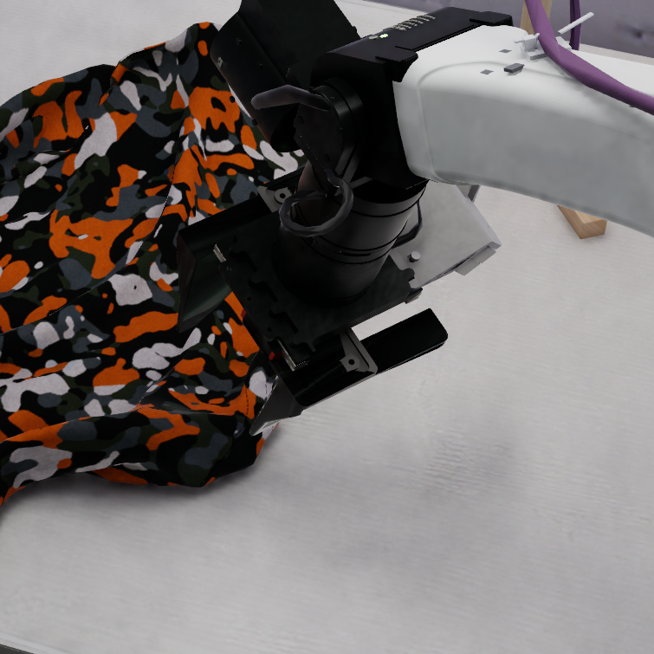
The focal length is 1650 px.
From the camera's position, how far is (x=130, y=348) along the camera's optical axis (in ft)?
3.522

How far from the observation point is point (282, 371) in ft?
2.811

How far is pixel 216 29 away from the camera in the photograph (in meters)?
1.224

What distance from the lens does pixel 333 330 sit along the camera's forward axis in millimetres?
857

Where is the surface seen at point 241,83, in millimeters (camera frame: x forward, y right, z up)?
(811, -42, 119)

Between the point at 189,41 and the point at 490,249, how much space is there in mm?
411

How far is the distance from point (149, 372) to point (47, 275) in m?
0.106

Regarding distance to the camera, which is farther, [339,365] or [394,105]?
[339,365]

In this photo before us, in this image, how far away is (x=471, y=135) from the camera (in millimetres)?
670

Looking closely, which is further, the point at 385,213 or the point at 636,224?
the point at 385,213

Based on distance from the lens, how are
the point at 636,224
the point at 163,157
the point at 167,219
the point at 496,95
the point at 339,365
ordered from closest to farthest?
the point at 636,224 → the point at 496,95 → the point at 339,365 → the point at 167,219 → the point at 163,157

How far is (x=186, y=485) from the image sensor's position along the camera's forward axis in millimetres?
1002

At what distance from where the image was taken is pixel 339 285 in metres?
0.841

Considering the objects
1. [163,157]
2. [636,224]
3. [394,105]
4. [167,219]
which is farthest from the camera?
[163,157]

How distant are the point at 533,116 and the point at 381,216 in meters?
0.160

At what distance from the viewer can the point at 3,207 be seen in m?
1.168

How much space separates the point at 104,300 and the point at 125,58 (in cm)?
23.4

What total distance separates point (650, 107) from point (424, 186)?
0.759 feet

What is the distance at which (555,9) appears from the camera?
1.392 meters

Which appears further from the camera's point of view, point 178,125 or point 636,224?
point 178,125

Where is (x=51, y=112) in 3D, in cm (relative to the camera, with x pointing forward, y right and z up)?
(120.9, -20.2, 15.7)

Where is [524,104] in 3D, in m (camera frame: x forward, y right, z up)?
(0.637, 0.076, 0.086)

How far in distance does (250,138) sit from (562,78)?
609 mm
